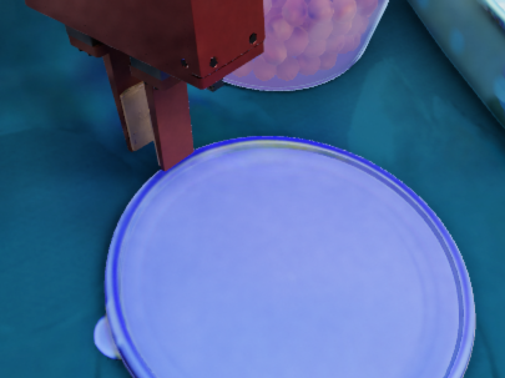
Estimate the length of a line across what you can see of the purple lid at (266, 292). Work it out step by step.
Actual span ≈ 20.7 cm
Endpoints: (105, 292), (472, 292)
Apparent span = 472 − 105 = 367 px
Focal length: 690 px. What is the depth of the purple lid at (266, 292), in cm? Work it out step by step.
Distance = focal length × actual span ÷ apparent span = 690 × 20.7 ÷ 367 = 38.9 cm
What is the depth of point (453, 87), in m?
0.506
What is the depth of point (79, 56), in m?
0.474
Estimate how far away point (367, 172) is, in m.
0.440
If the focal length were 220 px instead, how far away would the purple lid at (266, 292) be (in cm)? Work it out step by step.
Distance = focal length × actual span ÷ apparent span = 220 × 20.7 ÷ 367 = 12.4 cm
